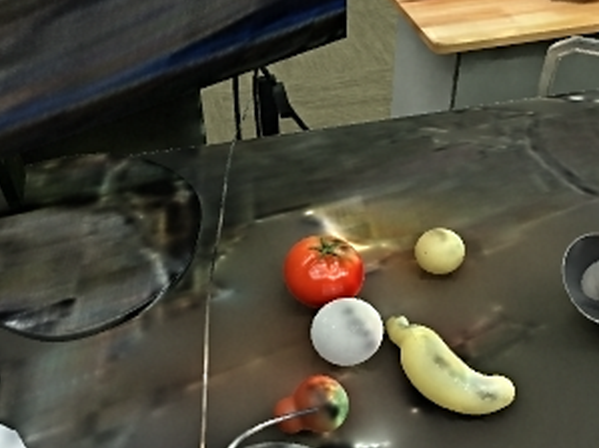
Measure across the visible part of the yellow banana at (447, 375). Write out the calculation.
Real size ≈ 8.5 cm
Endpoints: (391, 339), (500, 409)
Size in pixels = √((500 − 391)² + (409 − 339)²) = 130 px
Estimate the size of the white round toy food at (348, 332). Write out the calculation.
Real size ≈ 4.8 cm
Endpoints: (311, 332), (382, 332)
Size in pixels = 382 − 311 = 71 px
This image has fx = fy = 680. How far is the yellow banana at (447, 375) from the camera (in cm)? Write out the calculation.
Depth = focal length × real size ÷ size in pixels = 680 × 8.5 ÷ 130 = 44.5 cm
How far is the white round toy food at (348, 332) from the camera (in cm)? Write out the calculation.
Depth = focal length × real size ÷ size in pixels = 680 × 4.8 ÷ 71 = 46.0 cm
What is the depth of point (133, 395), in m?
0.47
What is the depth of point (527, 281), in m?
0.53
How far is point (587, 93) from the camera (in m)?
0.73
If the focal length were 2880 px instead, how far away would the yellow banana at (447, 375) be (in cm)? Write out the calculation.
Depth = focal length × real size ÷ size in pixels = 2880 × 8.5 ÷ 130 = 188.3 cm
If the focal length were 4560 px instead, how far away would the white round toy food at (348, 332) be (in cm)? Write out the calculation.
Depth = focal length × real size ÷ size in pixels = 4560 × 4.8 ÷ 71 = 308.3 cm
